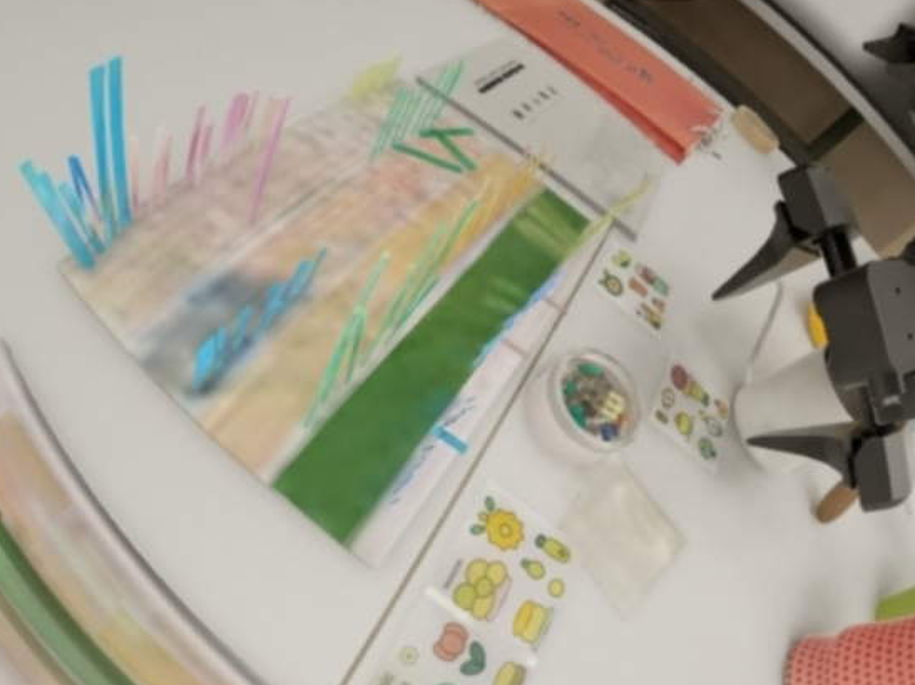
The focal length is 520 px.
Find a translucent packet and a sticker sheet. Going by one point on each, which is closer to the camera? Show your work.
Translucent packet: at (621, 505), depth ≈ 28.2 cm
Sticker sheet: at (626, 271), depth ≈ 40.4 cm
Compare the depths: 28.2 < 40.4
Closer to the camera: translucent packet
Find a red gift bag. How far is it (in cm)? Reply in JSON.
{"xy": [571, 32], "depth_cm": 62.2}
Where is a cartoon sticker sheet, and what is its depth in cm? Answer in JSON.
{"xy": [691, 410], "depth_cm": 35.9}
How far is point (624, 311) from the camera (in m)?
0.381
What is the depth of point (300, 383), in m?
0.228
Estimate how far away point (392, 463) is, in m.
0.231
